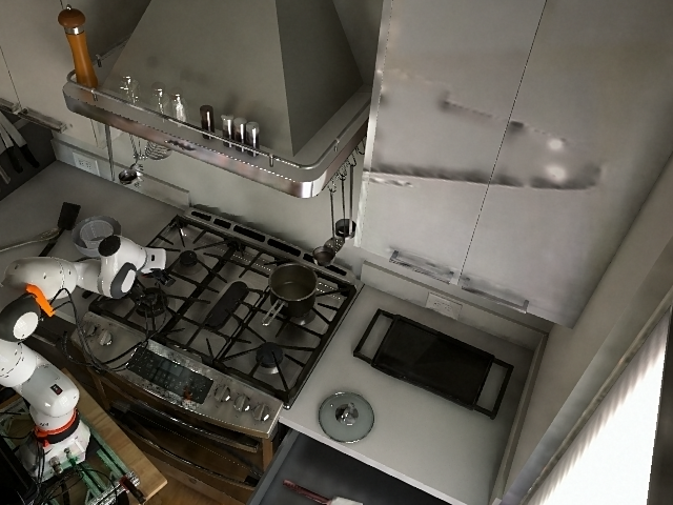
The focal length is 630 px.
the cabinet door at (528,244) depth (feet): 5
true distance the knife at (21,144) to the cabinet door at (528,244) (feet): 7
the black tray at (410,356) depth from viewpoint (feet): 7
Distance (the glass pot lid at (354,413), the black tray at (410,356)) (feet): 1
point (311,387) depth value (feet): 7
point (182,376) depth from viewpoint (feet): 7
